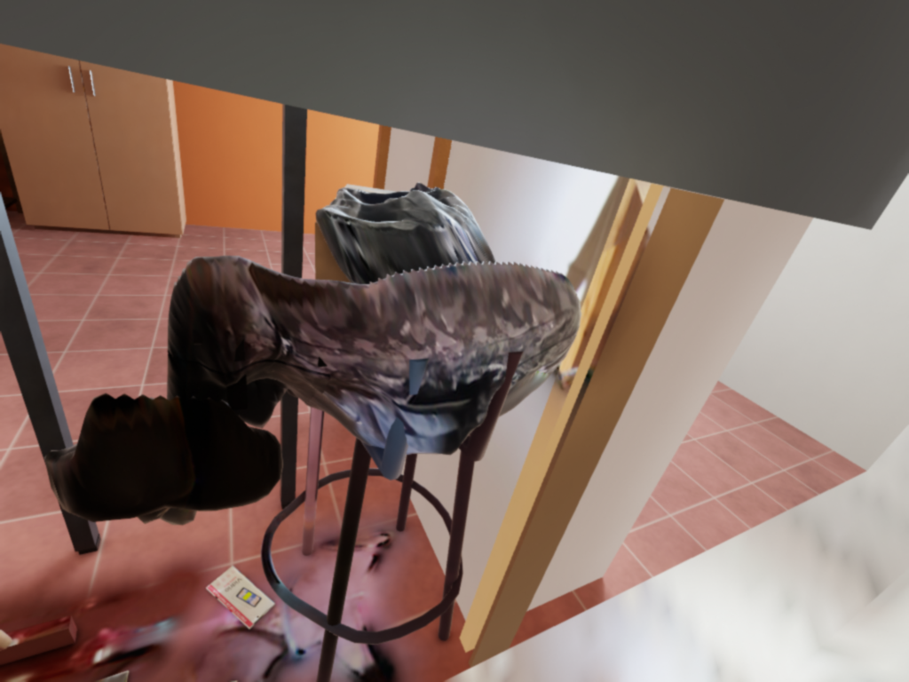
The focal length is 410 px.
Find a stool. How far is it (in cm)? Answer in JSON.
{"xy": [359, 474], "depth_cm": 70.1}
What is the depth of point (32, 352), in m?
0.820
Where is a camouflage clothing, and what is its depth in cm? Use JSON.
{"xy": [295, 328], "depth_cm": 41.5}
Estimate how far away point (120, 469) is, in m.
0.379
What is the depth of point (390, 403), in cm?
50.0
